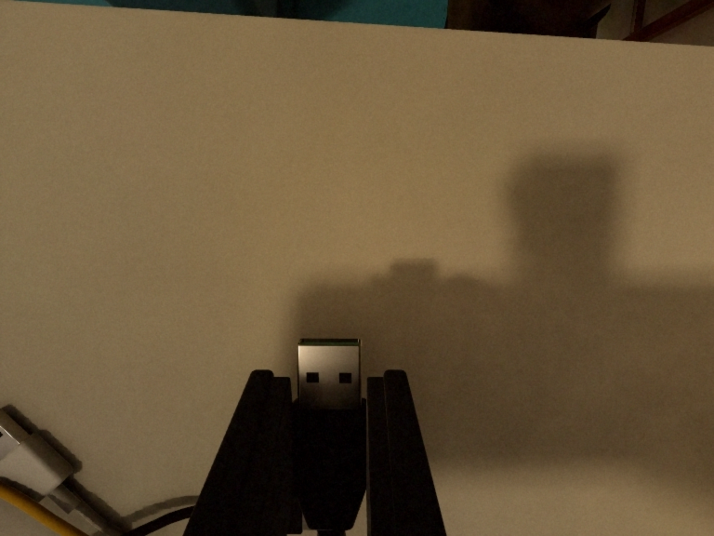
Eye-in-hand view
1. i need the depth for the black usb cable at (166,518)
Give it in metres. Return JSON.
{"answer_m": 0.136}
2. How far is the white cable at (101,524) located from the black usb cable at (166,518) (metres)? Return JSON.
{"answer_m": 0.025}
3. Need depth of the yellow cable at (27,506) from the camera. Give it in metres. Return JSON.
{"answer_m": 0.131}
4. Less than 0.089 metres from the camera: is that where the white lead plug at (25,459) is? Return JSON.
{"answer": false}
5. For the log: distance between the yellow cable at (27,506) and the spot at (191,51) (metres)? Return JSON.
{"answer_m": 0.139}
